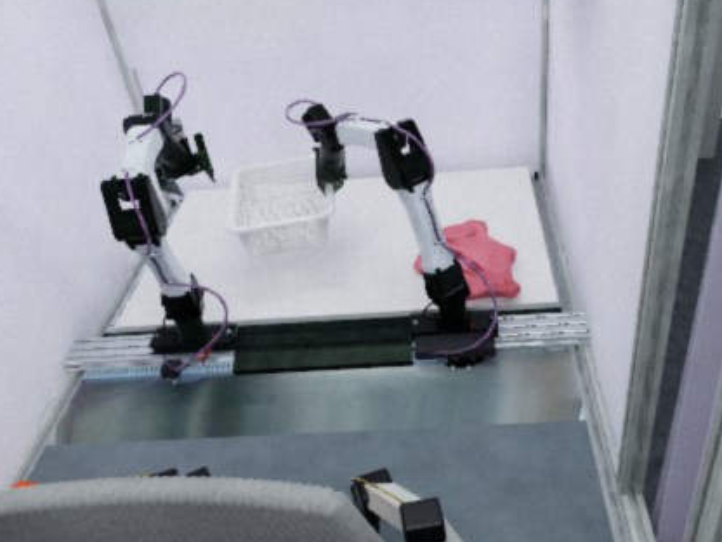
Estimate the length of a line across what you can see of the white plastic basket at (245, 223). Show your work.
Physical size ≈ 27.0 cm
Opposite edges: (227, 215), (334, 197)
Size in the image = √((334 - 227)² + (215 - 197)²) = 109 px
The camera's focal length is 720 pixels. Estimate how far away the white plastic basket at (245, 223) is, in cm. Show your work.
Distance = focal length · physical size / size in the image = 720 · 27.0 / 109 = 178.3 cm
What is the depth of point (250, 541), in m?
0.716
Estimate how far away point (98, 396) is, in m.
1.651
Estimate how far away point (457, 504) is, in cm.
131.8
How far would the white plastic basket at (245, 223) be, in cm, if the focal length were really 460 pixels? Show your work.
Distance = focal length · physical size / size in the image = 460 · 27.0 / 109 = 113.9 cm
